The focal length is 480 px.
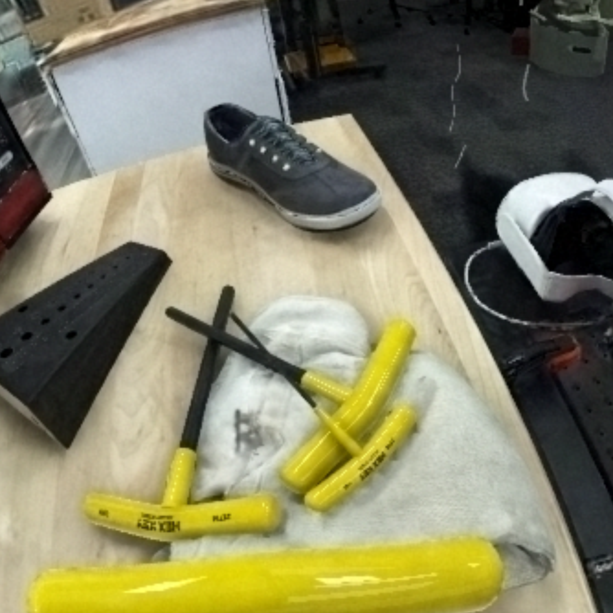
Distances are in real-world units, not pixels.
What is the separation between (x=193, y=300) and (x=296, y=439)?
0.570 ft

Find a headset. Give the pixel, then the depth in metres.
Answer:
[606,228], 0.474 metres

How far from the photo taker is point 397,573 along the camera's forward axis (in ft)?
0.207

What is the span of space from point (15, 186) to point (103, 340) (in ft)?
0.832

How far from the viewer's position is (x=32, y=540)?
262 mm

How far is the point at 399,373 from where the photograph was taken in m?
0.288

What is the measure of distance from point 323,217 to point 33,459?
0.311m

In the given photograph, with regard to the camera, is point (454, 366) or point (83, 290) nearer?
point (454, 366)

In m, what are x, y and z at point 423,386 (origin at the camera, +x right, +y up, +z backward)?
(0.069, -0.047, -0.276)

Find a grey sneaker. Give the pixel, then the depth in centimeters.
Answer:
[300, 195], 41.9 centimeters

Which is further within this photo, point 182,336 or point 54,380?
point 182,336

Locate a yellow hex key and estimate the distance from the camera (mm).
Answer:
(153, 610), 56 mm

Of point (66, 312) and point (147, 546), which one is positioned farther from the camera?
point (66, 312)

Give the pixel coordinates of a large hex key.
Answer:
(369, 404)

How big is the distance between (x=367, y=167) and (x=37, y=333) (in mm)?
366

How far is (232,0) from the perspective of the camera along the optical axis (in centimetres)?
141.1

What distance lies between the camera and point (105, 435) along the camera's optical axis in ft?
1.035

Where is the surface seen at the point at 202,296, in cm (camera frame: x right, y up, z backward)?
(-8.8, 0.9, -39.9)

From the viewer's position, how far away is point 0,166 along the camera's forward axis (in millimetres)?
435

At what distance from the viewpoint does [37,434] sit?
1.056 feet

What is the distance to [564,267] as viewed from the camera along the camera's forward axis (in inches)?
20.42

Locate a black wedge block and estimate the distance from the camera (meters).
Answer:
(61, 331), 0.341 meters
